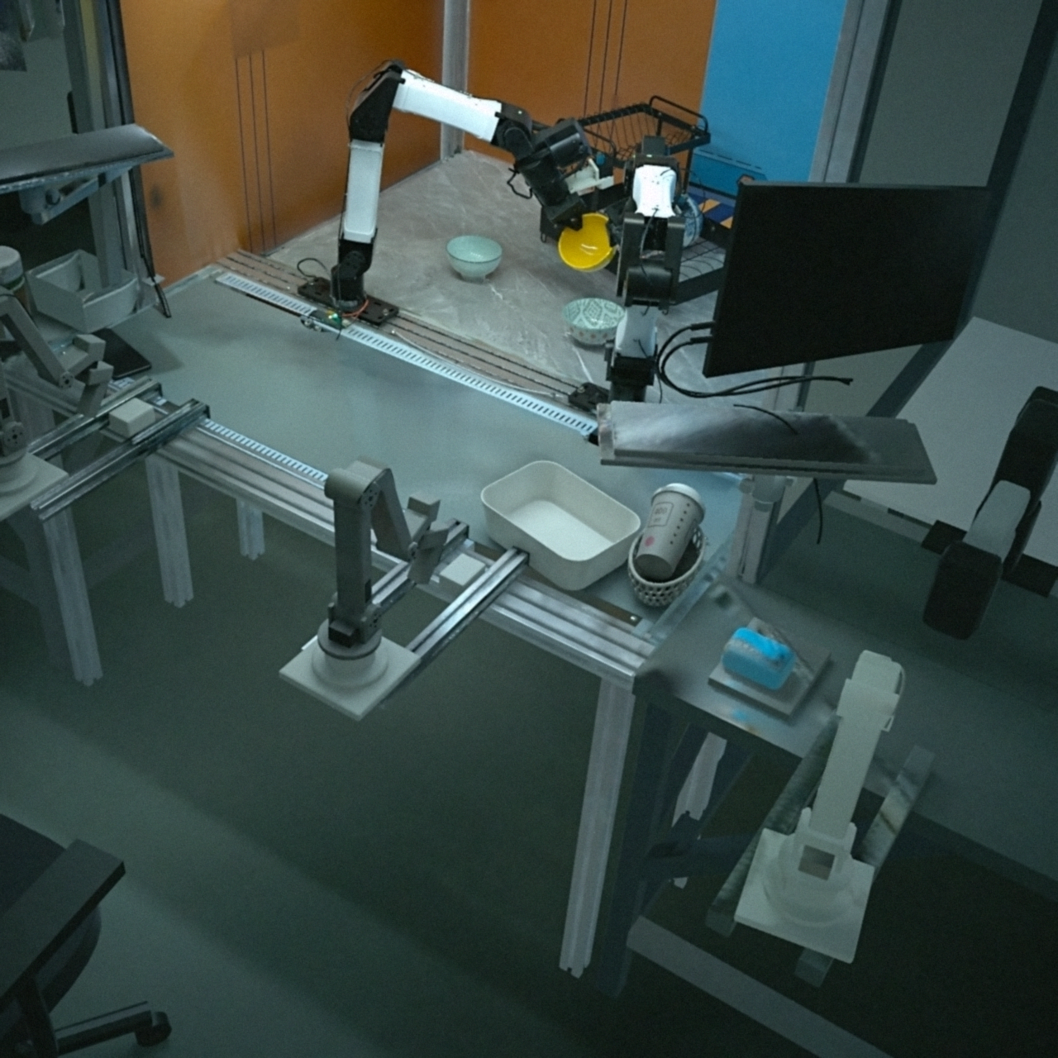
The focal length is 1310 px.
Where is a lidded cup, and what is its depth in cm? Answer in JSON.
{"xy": [672, 516], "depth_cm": 187.8}
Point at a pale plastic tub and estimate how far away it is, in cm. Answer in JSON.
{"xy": [575, 517], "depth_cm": 203.8}
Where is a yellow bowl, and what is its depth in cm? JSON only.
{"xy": [579, 250], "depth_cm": 247.7}
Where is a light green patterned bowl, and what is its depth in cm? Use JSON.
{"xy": [584, 321], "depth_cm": 248.2}
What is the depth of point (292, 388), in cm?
227.6
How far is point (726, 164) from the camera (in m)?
2.813
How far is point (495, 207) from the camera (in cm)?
288.2
